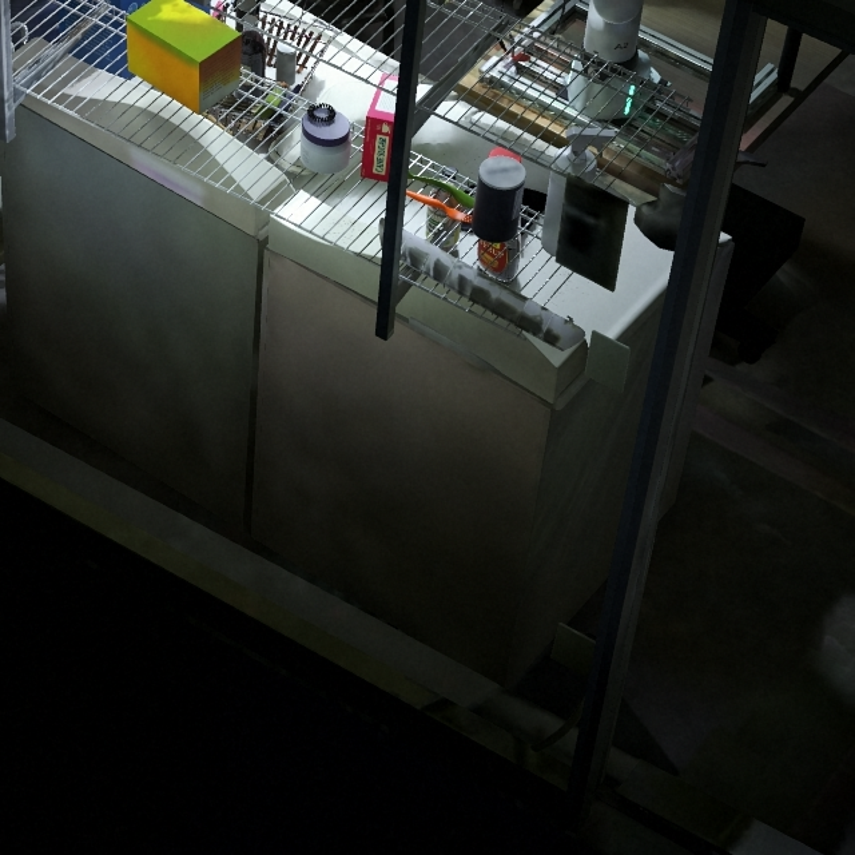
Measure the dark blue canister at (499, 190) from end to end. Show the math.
True size ≈ 15.7 cm
Endpoints: (492, 243), (504, 156)
Apparent size = √((504 − 492)² + (243 − 156)²) = 88 px
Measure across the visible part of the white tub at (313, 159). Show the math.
True size ≈ 8.9 cm
Endpoints: (300, 153), (349, 154)
Apparent size = √((349 − 300)² + (154 − 153)²) = 49 px
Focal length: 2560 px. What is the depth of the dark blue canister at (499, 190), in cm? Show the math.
Distance = focal length × true size ÷ apparent size = 2560 × 15.7 ÷ 88 = 456.7 cm
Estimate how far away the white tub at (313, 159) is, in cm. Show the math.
Distance = focal length × true size ÷ apparent size = 2560 × 8.9 ÷ 49 = 465.0 cm
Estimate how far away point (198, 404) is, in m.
5.461
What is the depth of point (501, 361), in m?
4.784
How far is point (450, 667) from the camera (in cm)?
541.0
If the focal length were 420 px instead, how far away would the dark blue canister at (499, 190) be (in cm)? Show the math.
Distance = focal length × true size ÷ apparent size = 420 × 15.7 ÷ 88 = 74.9 cm
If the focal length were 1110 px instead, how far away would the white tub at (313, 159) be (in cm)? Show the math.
Distance = focal length × true size ÷ apparent size = 1110 × 8.9 ÷ 49 = 201.6 cm
